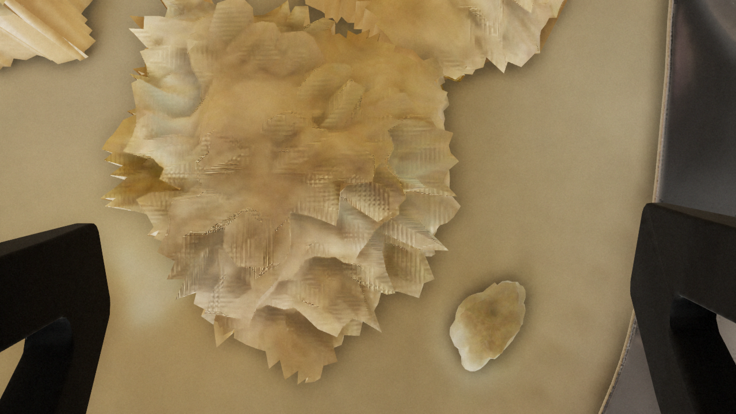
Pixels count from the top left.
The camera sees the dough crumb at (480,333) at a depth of 0.160 meters.
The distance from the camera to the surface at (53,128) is 0.165 meters.
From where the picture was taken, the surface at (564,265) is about 0.168 meters away.
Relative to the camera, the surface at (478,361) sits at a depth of 0.163 meters.
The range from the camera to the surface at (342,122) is 0.129 meters.
